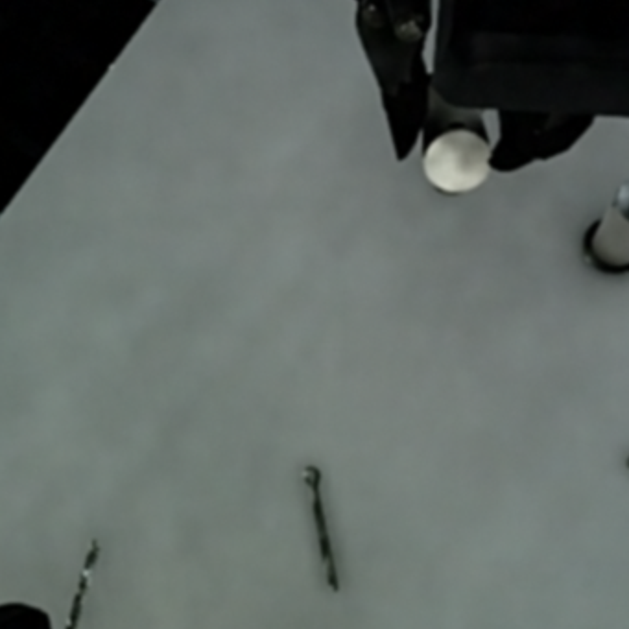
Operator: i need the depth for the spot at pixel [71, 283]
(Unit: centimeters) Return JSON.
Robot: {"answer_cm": 41.3}
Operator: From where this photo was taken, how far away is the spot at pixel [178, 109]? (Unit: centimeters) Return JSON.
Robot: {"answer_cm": 42.1}
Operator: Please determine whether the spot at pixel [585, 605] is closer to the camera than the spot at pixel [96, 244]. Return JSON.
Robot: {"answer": true}
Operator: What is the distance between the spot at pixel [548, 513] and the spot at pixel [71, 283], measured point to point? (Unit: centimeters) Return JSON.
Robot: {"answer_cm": 26.1}
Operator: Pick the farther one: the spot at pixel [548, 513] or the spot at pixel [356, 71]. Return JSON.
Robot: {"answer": "spot at pixel [356, 71]"}
